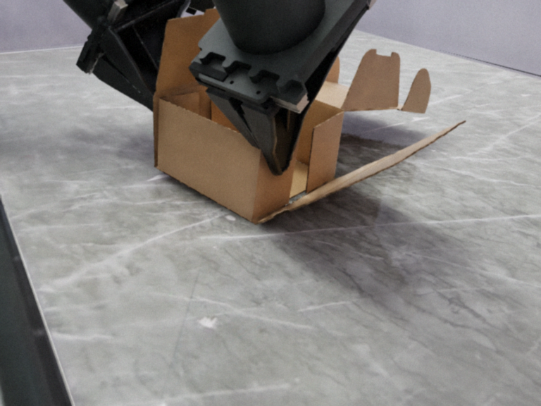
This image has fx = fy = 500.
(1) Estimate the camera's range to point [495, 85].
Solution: Approximately 68.9 centimetres.
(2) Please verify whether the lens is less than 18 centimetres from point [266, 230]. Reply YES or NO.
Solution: NO.
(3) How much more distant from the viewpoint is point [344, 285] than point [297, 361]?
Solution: Approximately 5.3 centimetres.
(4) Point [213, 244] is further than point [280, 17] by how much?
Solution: Approximately 7.7 centimetres.
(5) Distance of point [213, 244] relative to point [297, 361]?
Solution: Approximately 11.2 centimetres.
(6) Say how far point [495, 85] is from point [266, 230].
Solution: Approximately 49.5 centimetres.
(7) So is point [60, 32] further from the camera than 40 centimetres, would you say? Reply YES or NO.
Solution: YES.
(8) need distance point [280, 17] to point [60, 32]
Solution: Approximately 69.9 centimetres.
